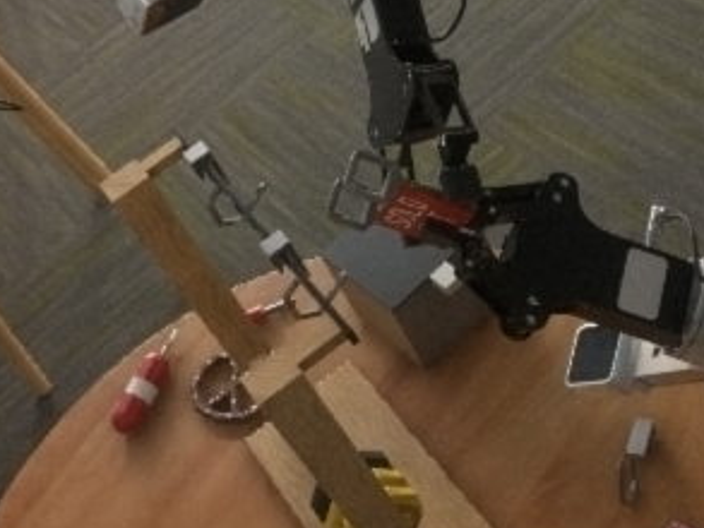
Looking at the red rounded cylinder near 154,370 and the spot at pixel 611,308, the one further back is the red rounded cylinder near 154,370.
Looking at the sign near 404,214 and the pretzel near 229,416, the one further back is the pretzel.
Looking at the spot at pixel 159,142 and the spot at pixel 366,375, the one further back is the spot at pixel 159,142.
Looking at the spot at pixel 34,210 and the spot at pixel 695,284, the one further back is the spot at pixel 34,210.
Looking at the spot at pixel 678,116 and the spot at pixel 685,370, the one further back is the spot at pixel 678,116.
The red rounded cylinder near 154,370 and the pretzel near 229,416 sit about 0.08 meters from each other.
